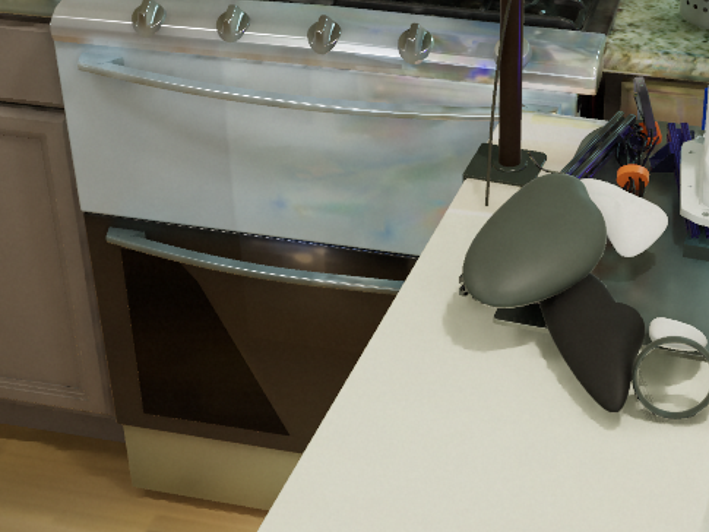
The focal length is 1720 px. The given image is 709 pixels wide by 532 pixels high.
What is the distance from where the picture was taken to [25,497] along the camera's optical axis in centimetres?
293.0

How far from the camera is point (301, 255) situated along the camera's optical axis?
2503 millimetres

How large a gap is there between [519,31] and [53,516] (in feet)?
4.442

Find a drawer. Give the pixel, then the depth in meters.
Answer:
(5, 44), 2.529 meters

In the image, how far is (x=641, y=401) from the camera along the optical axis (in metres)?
1.653

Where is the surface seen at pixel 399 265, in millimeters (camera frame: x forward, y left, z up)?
(2461, -65, 1)

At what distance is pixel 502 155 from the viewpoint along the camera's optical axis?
203.9 centimetres

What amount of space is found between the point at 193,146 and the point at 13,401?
2.450 ft

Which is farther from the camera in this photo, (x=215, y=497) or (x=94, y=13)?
(x=215, y=497)

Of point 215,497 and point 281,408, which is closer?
point 281,408

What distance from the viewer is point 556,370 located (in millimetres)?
1733

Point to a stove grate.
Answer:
(388,6)

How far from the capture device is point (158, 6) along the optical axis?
235.8cm

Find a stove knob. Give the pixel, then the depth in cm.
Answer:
[143,16], 233.3 cm

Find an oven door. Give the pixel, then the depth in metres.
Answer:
(142, 104), 2.432 metres

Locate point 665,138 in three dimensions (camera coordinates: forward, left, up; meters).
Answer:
(2.091, -0.380, 0.156)

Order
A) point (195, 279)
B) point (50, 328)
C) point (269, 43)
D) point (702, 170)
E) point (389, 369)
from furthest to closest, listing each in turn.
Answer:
point (50, 328), point (195, 279), point (269, 43), point (702, 170), point (389, 369)

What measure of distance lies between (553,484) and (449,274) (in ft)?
1.176

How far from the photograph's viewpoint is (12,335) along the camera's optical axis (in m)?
2.870

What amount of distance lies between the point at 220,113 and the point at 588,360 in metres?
0.891

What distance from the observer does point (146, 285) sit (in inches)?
103.24
